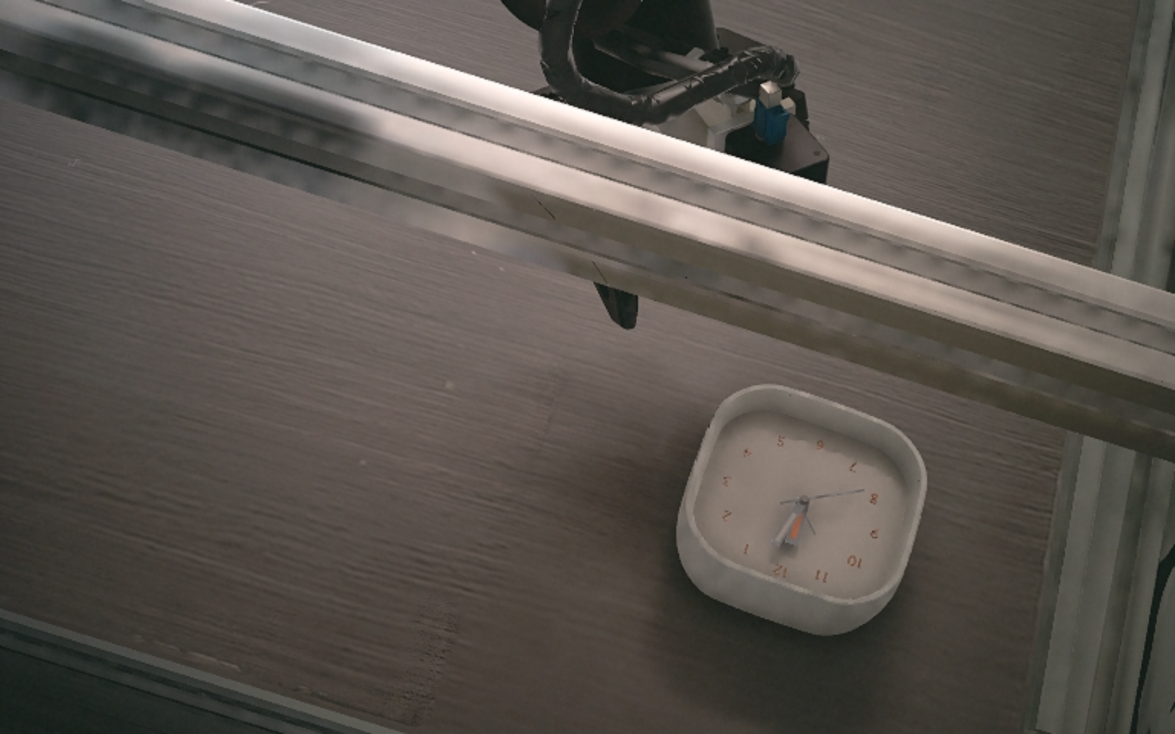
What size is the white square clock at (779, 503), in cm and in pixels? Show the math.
Actual size ≈ 9.6 cm
Endpoints: (690, 473), (911, 547)
Size in the image = √((911 - 690)² + (547 - 473)²) = 233 px
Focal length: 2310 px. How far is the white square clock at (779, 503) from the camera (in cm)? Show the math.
Distance from the camera = focal length · actual size / size in the image = 2310 · 9.6 / 233 = 95.2 cm
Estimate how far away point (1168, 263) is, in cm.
116.6
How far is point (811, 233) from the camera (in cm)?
57.9
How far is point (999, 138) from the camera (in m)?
1.140
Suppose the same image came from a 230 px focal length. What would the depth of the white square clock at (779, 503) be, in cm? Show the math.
Distance from the camera = focal length · actual size / size in the image = 230 · 9.6 / 233 = 9.5 cm
